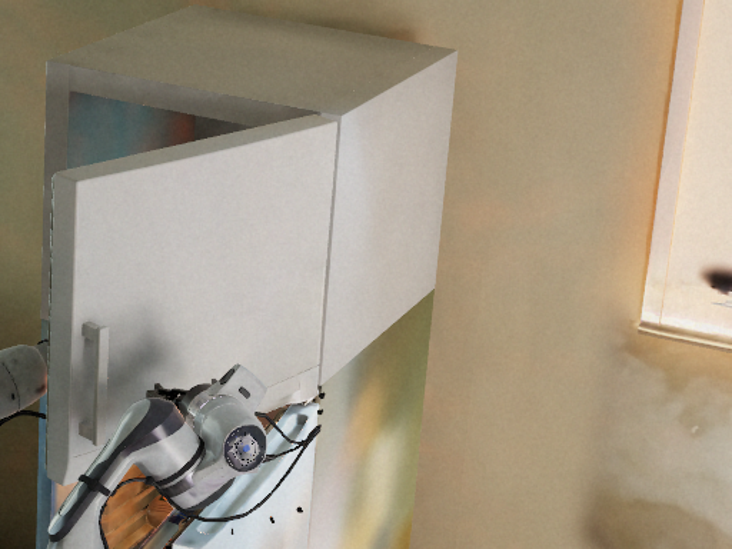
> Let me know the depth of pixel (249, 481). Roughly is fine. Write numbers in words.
Three hundred thirty centimetres
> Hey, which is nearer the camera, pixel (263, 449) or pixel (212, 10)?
Pixel (263, 449)
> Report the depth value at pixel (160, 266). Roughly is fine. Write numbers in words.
Three hundred fourteen centimetres
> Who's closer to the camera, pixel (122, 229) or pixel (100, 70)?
Pixel (122, 229)
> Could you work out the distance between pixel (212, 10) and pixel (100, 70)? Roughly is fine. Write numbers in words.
Fifty-seven centimetres
